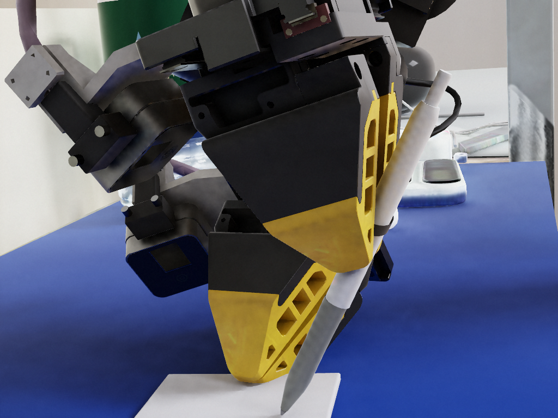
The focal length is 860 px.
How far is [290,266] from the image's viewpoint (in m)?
0.373

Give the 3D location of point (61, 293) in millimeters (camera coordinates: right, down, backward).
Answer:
(-141, 55, -557)

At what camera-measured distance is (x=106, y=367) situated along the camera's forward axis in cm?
42.1

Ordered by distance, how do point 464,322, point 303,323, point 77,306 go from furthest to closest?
1. point 77,306
2. point 464,322
3. point 303,323

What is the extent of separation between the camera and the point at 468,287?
0.507m

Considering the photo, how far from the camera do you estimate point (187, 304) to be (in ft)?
1.683

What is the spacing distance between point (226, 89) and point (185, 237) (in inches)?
5.74

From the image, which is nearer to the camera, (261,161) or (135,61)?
(261,161)

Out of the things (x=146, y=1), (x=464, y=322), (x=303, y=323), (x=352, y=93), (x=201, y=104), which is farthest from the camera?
(x=146, y=1)

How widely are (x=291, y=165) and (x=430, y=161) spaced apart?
581 mm

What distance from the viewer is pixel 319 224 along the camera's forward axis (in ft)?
0.958

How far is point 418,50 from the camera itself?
152.4 cm

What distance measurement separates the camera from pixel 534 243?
1.947ft

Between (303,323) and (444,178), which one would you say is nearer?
(303,323)

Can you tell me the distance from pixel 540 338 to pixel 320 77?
8.09 inches

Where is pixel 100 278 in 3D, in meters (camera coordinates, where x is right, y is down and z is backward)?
(-0.122, 0.048, -0.584)

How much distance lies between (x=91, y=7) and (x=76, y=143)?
55.7cm

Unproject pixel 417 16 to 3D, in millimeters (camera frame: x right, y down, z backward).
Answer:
(69, -96, -428)

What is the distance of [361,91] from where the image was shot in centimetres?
28.0

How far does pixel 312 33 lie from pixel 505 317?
0.794 ft

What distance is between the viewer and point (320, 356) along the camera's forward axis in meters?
0.332

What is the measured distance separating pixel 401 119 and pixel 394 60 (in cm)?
113.8
